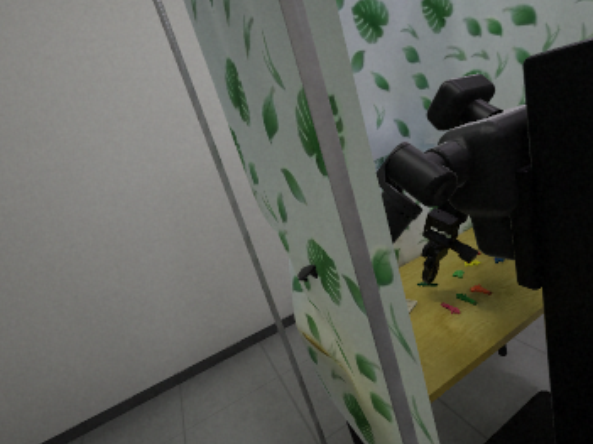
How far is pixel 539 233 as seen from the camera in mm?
642

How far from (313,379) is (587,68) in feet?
6.493

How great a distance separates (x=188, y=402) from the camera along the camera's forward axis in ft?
7.255

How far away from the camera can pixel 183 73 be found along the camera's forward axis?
109.3 centimetres

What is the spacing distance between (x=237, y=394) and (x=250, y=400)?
0.447 feet

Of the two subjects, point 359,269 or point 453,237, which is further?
point 453,237

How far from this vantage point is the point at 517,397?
1446 mm

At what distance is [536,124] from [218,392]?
7.438ft

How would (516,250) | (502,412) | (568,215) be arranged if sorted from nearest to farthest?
(568,215), (516,250), (502,412)

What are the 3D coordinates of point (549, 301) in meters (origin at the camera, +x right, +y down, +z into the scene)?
(0.552, 0.173, 0.673)

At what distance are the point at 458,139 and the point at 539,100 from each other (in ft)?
0.512

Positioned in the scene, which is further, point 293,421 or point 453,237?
point 293,421

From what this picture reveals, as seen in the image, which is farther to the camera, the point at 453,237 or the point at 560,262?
the point at 453,237

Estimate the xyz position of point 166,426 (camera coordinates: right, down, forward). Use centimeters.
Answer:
(-76.0, 122.6, 207.5)

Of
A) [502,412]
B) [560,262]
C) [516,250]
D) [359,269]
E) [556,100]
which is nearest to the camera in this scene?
[359,269]

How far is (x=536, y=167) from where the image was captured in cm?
60.3

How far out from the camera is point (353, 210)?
1.297 feet

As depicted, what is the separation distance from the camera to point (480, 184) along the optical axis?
66.6 cm

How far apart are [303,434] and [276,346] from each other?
2.708ft

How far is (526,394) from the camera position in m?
1.446

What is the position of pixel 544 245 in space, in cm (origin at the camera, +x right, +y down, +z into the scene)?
(51.2, 4.9, 64.0)

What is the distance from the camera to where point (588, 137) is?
0.509 metres

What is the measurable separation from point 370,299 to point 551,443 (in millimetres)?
1132
